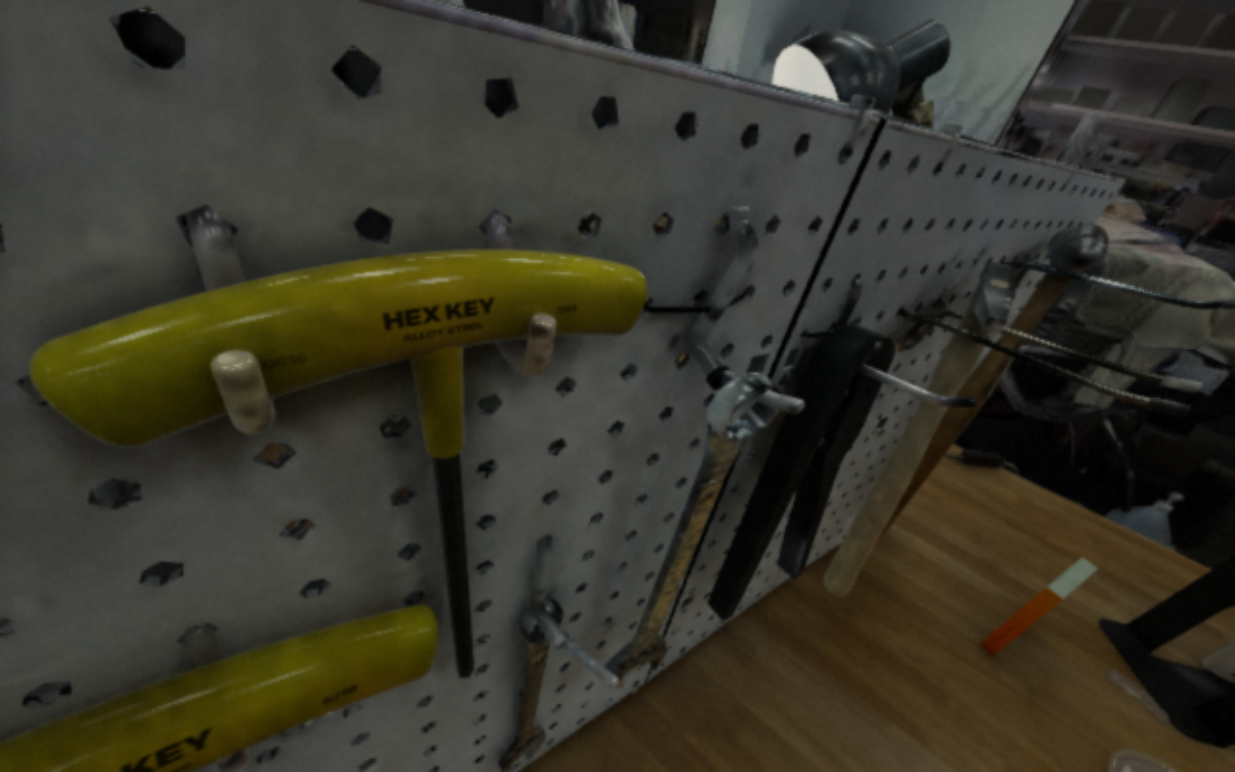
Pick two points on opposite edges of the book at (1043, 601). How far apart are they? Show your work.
Real size ≈ 12.8 cm
Opposite edges: (986, 651), (1089, 563)
Size in the image = √((1089 − 986)² + (651 − 563)²) = 135 px
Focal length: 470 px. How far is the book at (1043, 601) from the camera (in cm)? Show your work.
Distance = focal length × real size / size in the image = 470 × 12.8 / 135 = 44.6 cm
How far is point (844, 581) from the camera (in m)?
0.378
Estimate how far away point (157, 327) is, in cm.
6.6
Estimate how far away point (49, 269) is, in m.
0.069
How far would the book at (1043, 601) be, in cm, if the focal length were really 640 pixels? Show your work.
Distance = focal length × real size / size in the image = 640 × 12.8 / 135 = 60.7 cm
